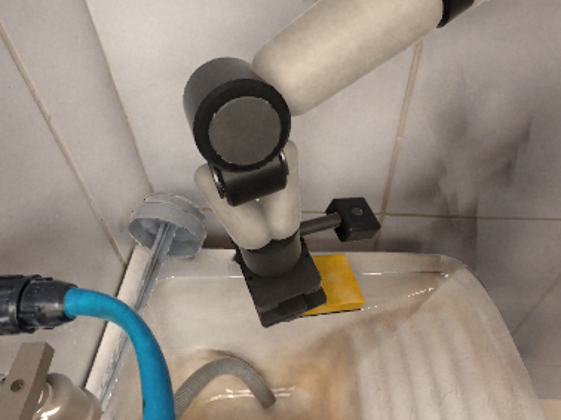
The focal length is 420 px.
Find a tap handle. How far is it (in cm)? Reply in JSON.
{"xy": [25, 370], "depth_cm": 17.7}
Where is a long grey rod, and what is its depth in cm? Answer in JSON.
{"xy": [181, 235], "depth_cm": 57.7}
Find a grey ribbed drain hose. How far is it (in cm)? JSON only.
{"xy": [224, 362], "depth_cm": 61.9}
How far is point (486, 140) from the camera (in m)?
0.563
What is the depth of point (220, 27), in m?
0.459
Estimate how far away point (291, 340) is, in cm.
65.8
